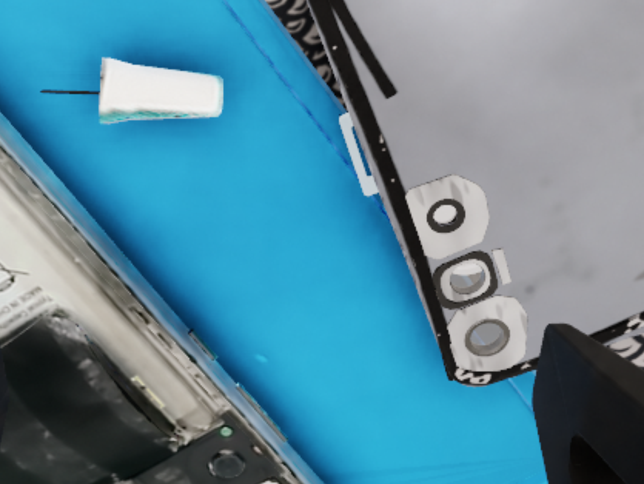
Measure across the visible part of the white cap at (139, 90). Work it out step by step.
Actual span ≈ 3.3 cm
Endpoints: (40, 90), (223, 90)
Span in pixels = 223 - 40 = 183 px
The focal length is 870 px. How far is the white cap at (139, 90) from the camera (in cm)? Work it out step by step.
Distance = focal length * actual span / span in pixels = 870 * 3.3 / 183 = 15.7 cm
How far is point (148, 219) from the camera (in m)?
0.176
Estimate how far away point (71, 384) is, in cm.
17.5
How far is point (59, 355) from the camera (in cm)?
17.5
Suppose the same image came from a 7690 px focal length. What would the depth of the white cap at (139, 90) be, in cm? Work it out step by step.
Distance = focal length * actual span / span in pixels = 7690 * 3.3 / 183 = 138.7 cm
